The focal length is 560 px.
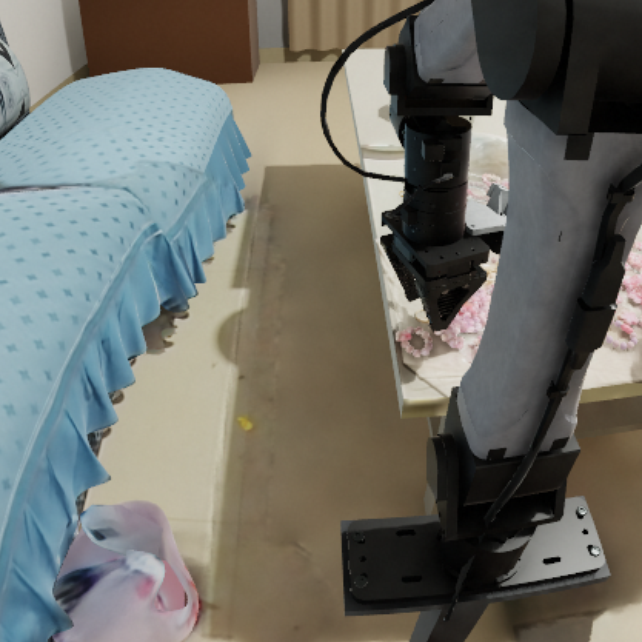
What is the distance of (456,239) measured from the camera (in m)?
0.483

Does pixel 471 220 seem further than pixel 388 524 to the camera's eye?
Yes

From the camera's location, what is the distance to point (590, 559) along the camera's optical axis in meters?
0.376

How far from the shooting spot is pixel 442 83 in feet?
1.213

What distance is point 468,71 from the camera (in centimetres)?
34.0

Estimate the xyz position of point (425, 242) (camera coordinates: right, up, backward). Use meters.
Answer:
(0.093, 0.069, -0.481)

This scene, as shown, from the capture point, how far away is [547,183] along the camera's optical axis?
0.623 ft

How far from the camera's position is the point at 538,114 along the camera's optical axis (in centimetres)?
18.0

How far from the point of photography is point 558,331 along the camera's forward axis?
0.235 metres

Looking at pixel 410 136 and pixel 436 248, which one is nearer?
pixel 410 136

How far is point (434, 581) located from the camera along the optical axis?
1.242 feet

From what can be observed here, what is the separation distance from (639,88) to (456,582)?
13.79 inches

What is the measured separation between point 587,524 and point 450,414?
7.01 inches

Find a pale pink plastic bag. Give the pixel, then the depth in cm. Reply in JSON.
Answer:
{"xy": [122, 544], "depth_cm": 70.7}

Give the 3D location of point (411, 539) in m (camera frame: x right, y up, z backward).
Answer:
(0.069, -0.171, -0.407)

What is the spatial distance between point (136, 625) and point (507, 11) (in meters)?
0.827

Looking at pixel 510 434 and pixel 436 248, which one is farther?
pixel 436 248

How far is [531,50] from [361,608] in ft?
1.230
